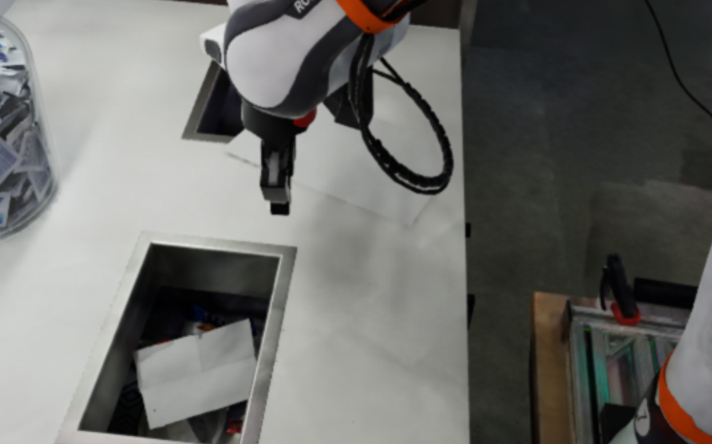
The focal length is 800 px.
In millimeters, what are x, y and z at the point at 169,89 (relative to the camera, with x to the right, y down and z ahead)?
(-275, -195, 1182)

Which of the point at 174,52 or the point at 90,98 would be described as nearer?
the point at 90,98

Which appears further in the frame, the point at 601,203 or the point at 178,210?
the point at 601,203

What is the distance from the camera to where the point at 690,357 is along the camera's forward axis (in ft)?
2.162

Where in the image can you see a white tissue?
(167,396)

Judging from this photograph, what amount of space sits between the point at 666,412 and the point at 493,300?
1.369 m

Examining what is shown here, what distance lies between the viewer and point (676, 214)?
2.348 meters

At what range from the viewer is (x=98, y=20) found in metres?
1.311

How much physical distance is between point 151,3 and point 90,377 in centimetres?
76.5

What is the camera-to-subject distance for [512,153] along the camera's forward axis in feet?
8.249

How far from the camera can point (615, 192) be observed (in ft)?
7.881

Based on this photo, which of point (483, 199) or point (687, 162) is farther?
point (687, 162)

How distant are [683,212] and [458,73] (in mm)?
1375

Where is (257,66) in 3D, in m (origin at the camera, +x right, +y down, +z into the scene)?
(-0.076, -0.120, 0.618)

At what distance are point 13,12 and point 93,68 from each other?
0.733 ft

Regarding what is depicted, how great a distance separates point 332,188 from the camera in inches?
40.90

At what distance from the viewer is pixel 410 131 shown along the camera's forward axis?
1137mm

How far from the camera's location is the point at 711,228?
231.0cm
